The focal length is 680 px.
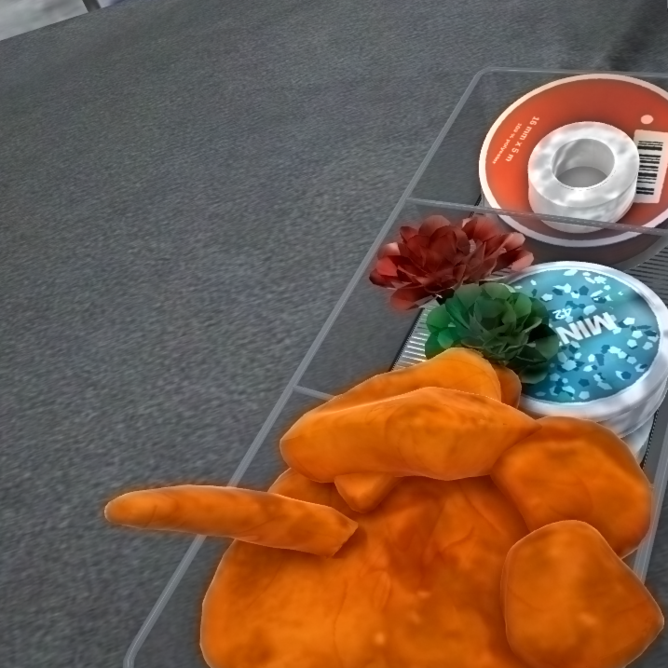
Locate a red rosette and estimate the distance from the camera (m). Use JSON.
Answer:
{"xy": [436, 255], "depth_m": 0.273}

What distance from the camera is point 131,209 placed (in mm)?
464

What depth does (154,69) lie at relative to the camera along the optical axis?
1.952 feet

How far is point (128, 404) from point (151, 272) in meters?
0.099

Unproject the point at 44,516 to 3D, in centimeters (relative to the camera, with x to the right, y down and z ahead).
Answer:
(-13.4, 8.5, 31.5)

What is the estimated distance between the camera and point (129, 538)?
0.297 meters

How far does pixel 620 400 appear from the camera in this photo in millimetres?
236

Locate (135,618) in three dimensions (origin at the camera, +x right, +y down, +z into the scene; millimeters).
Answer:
(-80, 114, 272)

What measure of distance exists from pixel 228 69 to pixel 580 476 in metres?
0.475

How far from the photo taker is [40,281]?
434 mm

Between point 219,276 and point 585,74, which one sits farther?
point 219,276

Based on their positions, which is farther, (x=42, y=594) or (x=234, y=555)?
(x=42, y=594)

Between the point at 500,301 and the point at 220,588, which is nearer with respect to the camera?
the point at 220,588

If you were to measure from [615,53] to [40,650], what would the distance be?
1.545ft

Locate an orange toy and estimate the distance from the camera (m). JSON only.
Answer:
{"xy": [496, 552], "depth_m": 0.200}

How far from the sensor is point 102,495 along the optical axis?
0.315m

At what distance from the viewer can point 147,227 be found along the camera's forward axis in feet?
1.462

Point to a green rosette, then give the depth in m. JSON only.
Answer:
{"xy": [496, 305], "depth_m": 0.245}

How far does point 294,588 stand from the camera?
20.9cm

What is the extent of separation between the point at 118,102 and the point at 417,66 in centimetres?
24.8
